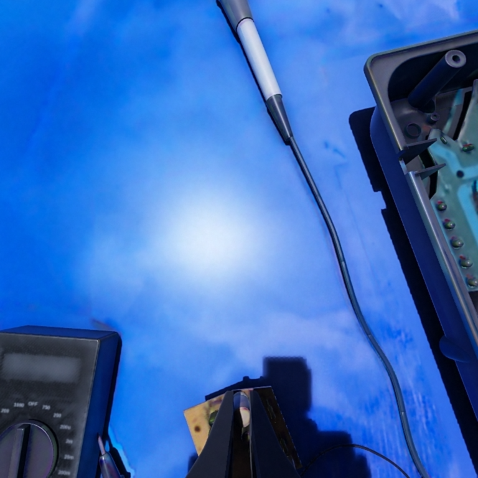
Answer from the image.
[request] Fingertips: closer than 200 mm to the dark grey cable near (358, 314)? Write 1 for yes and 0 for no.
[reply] 1
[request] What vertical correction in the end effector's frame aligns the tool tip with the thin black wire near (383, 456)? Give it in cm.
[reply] Move the gripper 6.8 cm down.
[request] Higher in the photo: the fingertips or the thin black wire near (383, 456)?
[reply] The fingertips are higher in the photo.
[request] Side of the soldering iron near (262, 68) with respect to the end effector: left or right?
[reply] Easy: right.
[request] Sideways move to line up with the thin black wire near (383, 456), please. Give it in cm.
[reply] My estimate is 8.5 cm right.
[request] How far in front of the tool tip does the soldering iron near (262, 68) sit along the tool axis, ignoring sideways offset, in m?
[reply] The soldering iron near (262, 68) is 0.135 m ahead.
